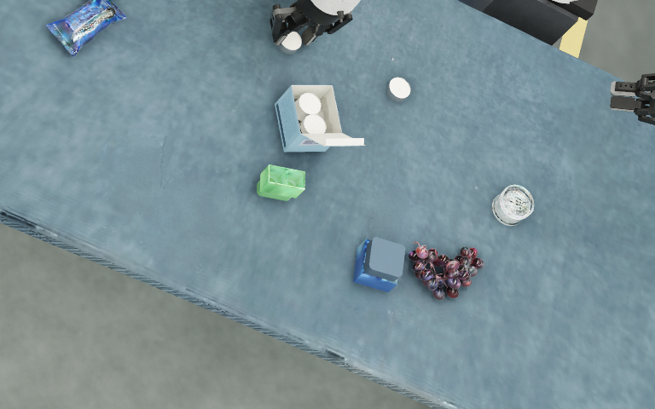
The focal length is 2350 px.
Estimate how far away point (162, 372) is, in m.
4.347
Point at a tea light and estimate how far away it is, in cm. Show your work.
Location: (306, 104)
Opposite edges: (299, 114), (317, 96)
Size in the image = sqrt((317 - 299)^2 + (114 - 96)^2) = 25 px
Physical size: about 4.1 cm
Depth = focal length * physical size / size in the image = 2350 * 4.1 / 25 = 385.4 cm
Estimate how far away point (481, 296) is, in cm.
376.9
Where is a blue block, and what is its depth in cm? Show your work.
Location: (376, 254)
Opposite edges: (372, 287), (386, 239)
Size in the image = sqrt((386 - 372)^2 + (287 - 239)^2) = 50 px
Physical size: about 8.1 cm
Depth = focal length * physical size / size in the image = 2350 * 8.1 / 50 = 380.7 cm
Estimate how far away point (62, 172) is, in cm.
355.8
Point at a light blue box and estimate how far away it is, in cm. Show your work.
Location: (286, 126)
Opposite edges: (313, 85), (323, 151)
Size in the image = sqrt((323 - 313)^2 + (151 - 85)^2) = 67 px
Physical size: about 10.9 cm
Depth = focal length * physical size / size in the image = 2350 * 10.9 / 67 = 382.3 cm
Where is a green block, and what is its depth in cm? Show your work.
Location: (276, 186)
Opposite edges: (260, 179), (304, 187)
Size in the image = sqrt((304 - 260)^2 + (187 - 179)^2) = 45 px
Physical size: about 7.0 cm
Depth = focal length * physical size / size in the image = 2350 * 7.0 / 45 = 365.6 cm
